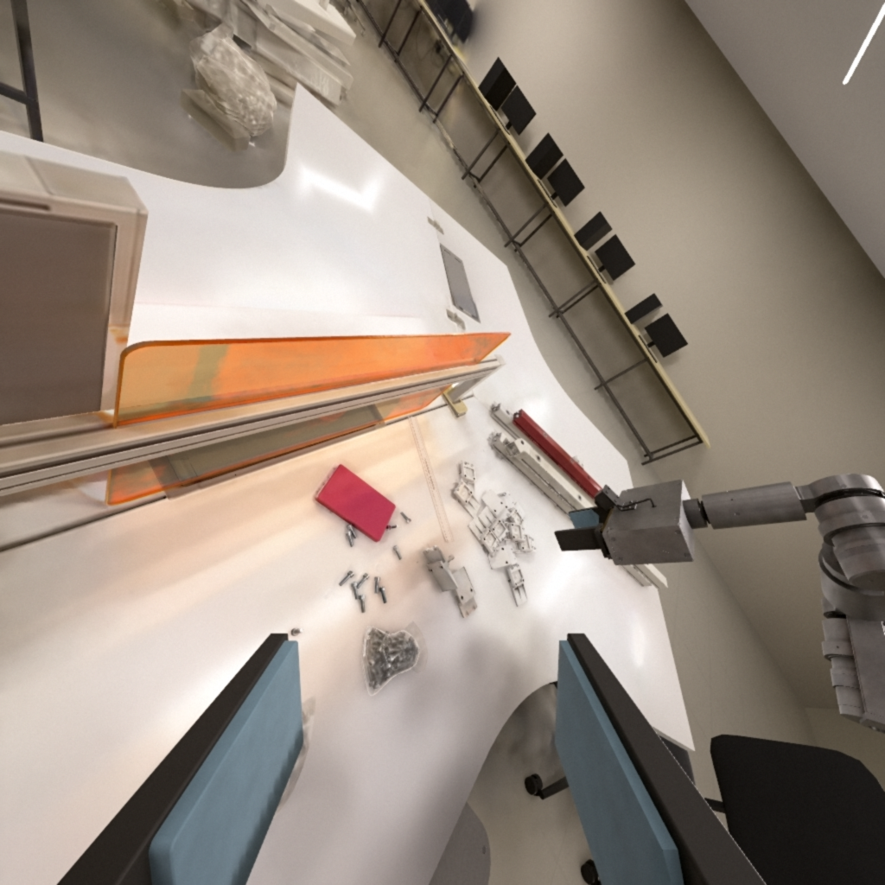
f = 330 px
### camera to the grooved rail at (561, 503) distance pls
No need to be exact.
Roughly 107 centimetres from the viewpoint.

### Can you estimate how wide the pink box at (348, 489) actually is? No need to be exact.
8 centimetres, roughly.

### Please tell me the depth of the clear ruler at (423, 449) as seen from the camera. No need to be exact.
Estimated at 78 centimetres.

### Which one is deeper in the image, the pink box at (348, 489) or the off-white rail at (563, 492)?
The off-white rail, I'd say.

